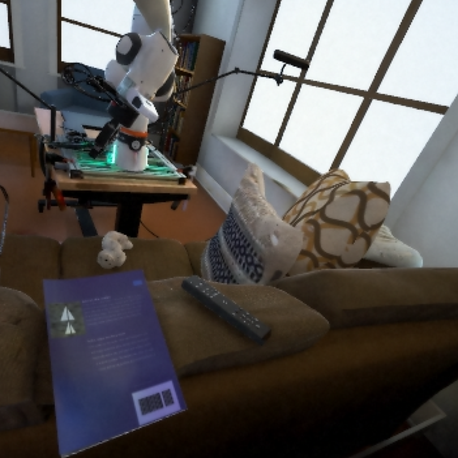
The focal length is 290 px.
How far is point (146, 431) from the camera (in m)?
0.49
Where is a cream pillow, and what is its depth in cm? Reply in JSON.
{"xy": [252, 219], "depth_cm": 96.3}
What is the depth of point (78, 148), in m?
1.27
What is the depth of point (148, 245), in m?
1.31
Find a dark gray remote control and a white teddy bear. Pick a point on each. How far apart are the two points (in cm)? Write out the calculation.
Dark gray remote control: pixel (242, 316), depth ≈ 50.9 cm
White teddy bear: pixel (115, 247), depth ≈ 113.5 cm
Offset in the image plane ≈ 40.9 cm
Depth offset = 113.5 − 50.9 = 62.6 cm
Total distance = √(offset in the image plane² + depth offset²) = √(40.9² + 62.6²) = 74.8 cm
